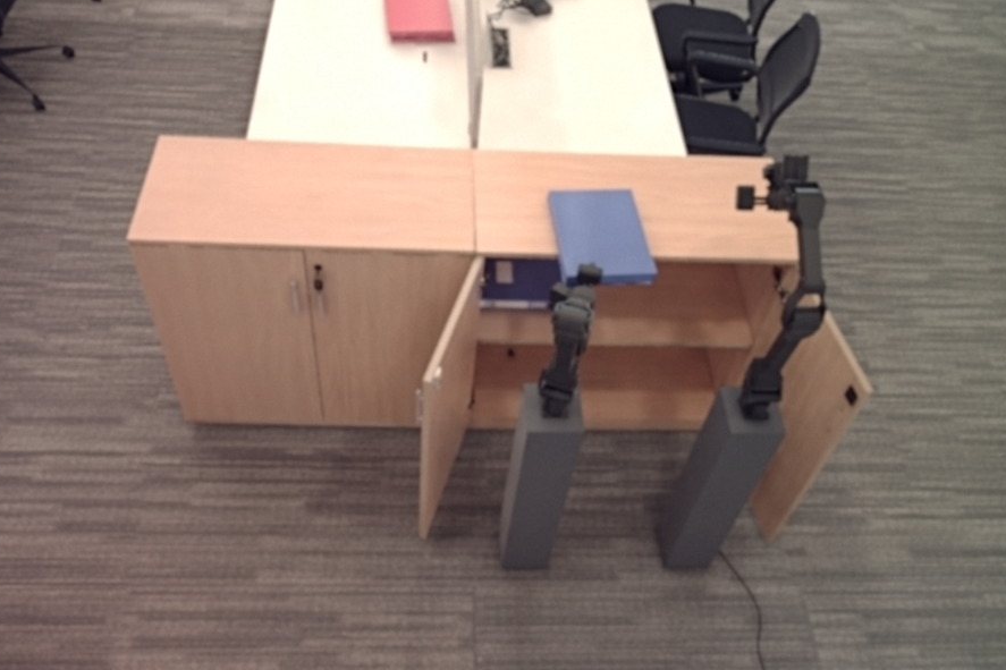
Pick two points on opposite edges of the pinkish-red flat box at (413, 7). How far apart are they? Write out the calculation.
Physical span: about 22.5 cm
Endpoints: (385, 8), (449, 7)
Apparent span = sqrt((449 - 385)^2 + (8 - 7)^2) = 64 px
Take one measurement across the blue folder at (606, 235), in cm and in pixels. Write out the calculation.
Physical span: about 24.2 cm
Endpoints: (554, 238), (645, 234)
Apparent span = sqrt((645 - 554)^2 + (238 - 234)^2) = 91 px
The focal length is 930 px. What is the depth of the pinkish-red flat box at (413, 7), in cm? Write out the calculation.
Depth = focal length * physical span / apparent span = 930 * 22.5 / 64 = 327.0 cm
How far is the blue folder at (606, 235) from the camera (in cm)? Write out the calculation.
Depth = focal length * physical span / apparent span = 930 * 24.2 / 91 = 247.3 cm
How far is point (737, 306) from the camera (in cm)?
293.8
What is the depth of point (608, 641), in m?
2.700
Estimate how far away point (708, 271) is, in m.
3.028
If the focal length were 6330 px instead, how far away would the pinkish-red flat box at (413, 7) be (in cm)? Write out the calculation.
Depth = focal length * physical span / apparent span = 6330 * 22.5 / 64 = 2225.4 cm
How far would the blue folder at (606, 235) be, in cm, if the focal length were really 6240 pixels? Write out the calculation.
Depth = focal length * physical span / apparent span = 6240 * 24.2 / 91 = 1659.4 cm
